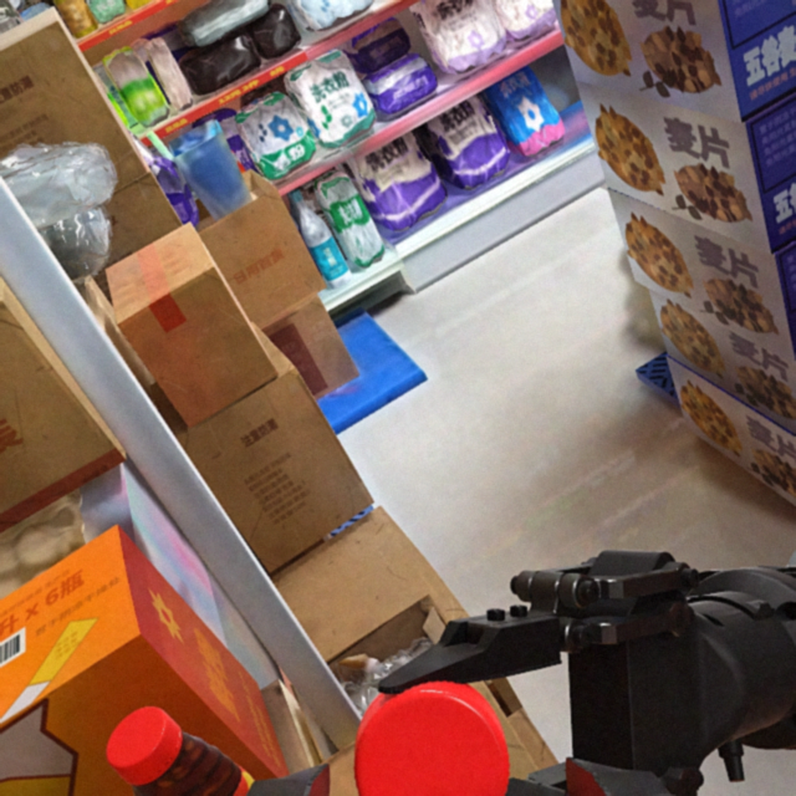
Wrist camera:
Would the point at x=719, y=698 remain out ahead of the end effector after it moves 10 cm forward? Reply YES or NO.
NO
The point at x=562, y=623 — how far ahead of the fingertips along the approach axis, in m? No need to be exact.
Roughly 0.04 m.
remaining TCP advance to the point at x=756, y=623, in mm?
About 100 mm, forward only.
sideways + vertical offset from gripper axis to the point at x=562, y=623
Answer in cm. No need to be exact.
Aligning the claw with the point at x=562, y=623 in the end effector's frame takes 4 cm to the right and 3 cm up.
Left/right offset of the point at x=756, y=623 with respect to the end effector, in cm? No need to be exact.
For the point at x=756, y=623: 12 cm to the right.
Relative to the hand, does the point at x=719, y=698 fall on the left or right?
Right, I think.
